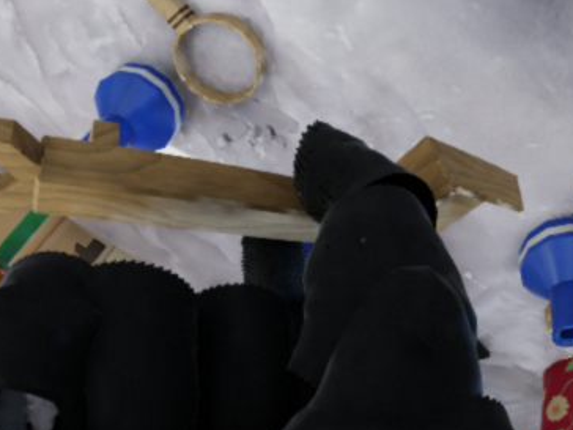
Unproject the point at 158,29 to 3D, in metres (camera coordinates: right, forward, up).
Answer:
(-0.102, 0.316, 0.156)

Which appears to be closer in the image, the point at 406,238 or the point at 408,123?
the point at 406,238

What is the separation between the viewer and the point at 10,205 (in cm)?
7.8

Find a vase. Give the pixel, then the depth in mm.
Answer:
(545,263), 312 mm

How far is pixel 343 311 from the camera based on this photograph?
0.054 meters

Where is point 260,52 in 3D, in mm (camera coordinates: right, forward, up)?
(-17, 298, 120)

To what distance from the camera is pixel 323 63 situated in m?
0.301

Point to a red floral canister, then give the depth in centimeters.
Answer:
[569, 391], 40.6 centimeters

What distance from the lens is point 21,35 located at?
1.156 feet

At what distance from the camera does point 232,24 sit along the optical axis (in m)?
0.282

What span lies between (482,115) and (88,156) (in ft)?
0.947

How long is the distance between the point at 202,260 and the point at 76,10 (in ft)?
1.121

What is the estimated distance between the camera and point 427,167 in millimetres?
116

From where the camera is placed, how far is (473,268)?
397 mm

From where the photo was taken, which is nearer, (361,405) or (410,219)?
(361,405)

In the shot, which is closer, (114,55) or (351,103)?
(351,103)

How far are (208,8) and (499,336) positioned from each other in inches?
18.41

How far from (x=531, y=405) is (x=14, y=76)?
855 millimetres

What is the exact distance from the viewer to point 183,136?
395 millimetres
